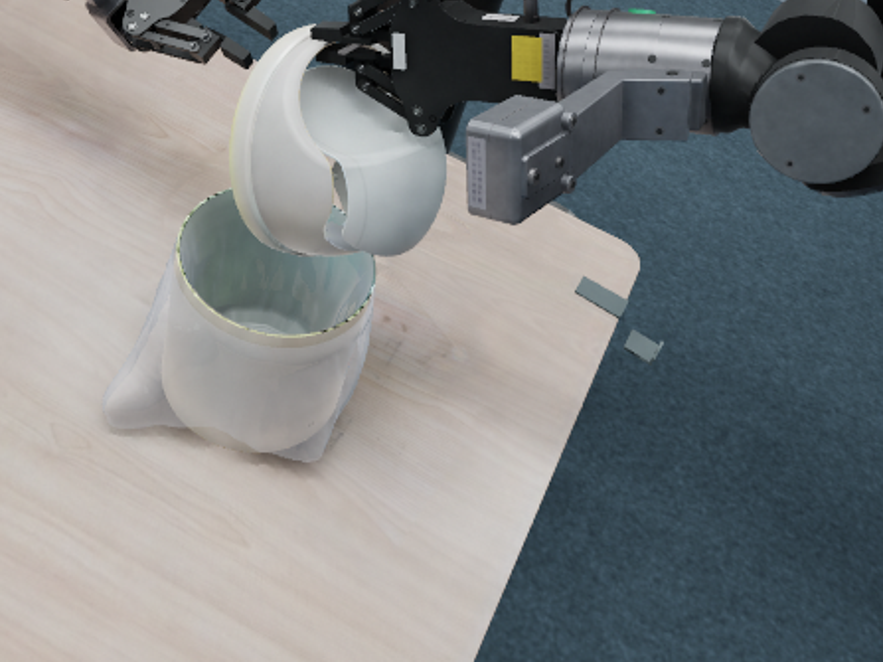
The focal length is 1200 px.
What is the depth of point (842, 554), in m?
1.575
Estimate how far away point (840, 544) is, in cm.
158.6
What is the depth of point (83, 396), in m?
0.821
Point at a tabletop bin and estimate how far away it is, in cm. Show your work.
Location: (269, 382)
Edge pixels: (154, 299), (353, 390)
Size in pixels = sqrt((353 - 154)^2 + (390 - 299)^2) = 219 px
True size ≈ 14.4 cm
Depth = focal length * true size / size in pixels = 1200 * 14.4 / 219 = 78.9 cm
